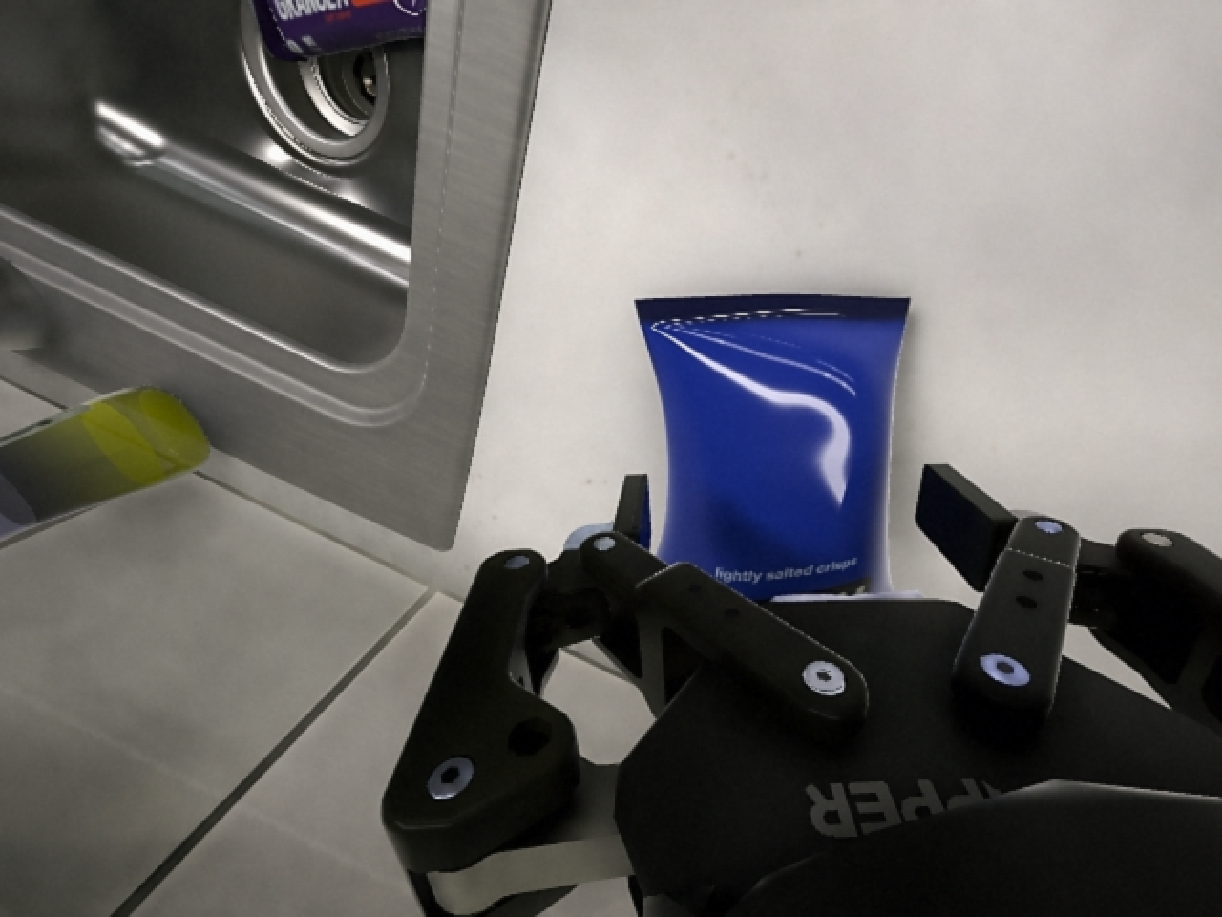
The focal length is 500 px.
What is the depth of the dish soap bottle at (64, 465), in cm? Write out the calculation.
True size: about 5.2 cm
Endpoints: (47, 418), (80, 510)
Size in pixels = sqrt((80 - 47)^2 + (510 - 418)^2) = 98 px
Distance = focal length * true size / size in pixels = 500 * 5.2 / 98 = 26.5 cm
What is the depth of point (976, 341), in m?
0.198
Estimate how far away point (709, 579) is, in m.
0.091
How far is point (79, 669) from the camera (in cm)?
24.6
